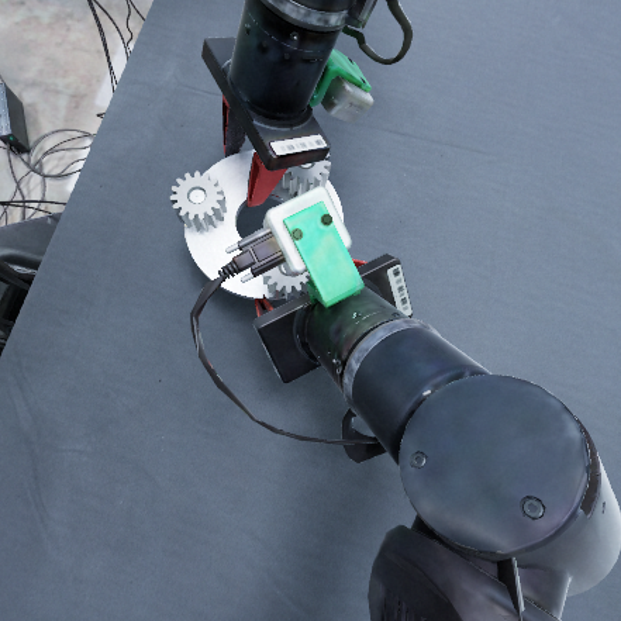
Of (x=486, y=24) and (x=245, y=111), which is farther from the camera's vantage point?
(x=486, y=24)

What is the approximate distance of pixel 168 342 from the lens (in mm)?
385

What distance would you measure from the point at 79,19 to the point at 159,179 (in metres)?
1.693

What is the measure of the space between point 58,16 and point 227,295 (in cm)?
186.7

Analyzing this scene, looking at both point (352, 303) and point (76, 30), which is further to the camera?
point (76, 30)

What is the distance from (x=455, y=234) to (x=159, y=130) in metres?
0.334

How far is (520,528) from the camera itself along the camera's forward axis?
0.381ft

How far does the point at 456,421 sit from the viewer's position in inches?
5.82

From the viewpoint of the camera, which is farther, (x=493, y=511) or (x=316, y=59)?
(x=316, y=59)

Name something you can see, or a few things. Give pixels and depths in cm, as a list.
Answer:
- planetary gear (187, 210): 31.9 cm

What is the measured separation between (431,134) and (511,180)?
99mm

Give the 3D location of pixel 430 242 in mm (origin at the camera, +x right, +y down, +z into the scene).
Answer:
(121, -68, 418)

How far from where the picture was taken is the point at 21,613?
326 millimetres

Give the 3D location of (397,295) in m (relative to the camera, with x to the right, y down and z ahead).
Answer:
(0.061, -0.011, 0.288)

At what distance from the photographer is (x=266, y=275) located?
12.35 inches

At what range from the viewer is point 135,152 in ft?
1.422

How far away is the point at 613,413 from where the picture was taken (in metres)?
0.381

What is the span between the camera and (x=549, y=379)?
387 millimetres
